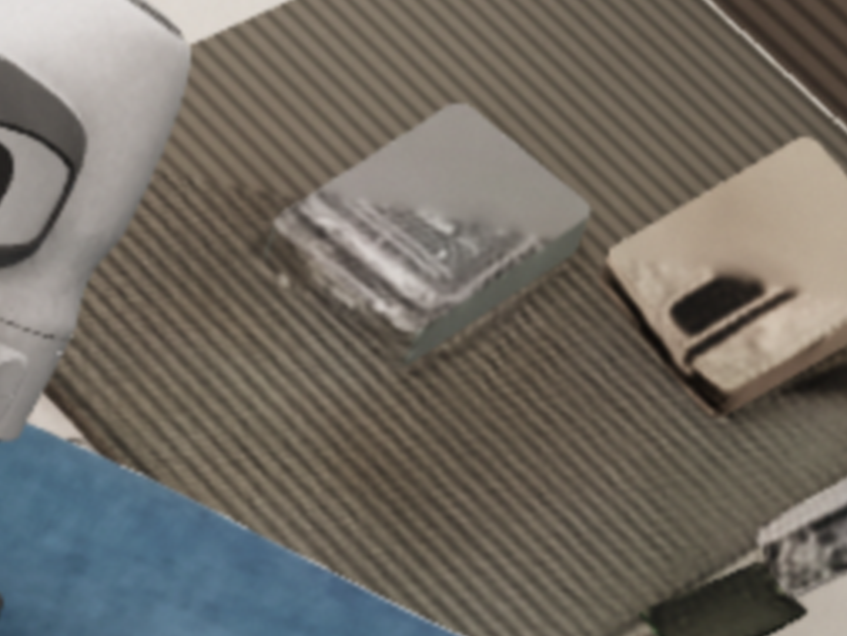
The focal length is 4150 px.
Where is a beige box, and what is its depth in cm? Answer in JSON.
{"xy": [708, 266], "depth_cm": 232.2}
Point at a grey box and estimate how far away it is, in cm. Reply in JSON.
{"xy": [493, 235], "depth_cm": 230.3}
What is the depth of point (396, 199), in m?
2.31
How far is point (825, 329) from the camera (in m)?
2.31
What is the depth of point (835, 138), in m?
2.43
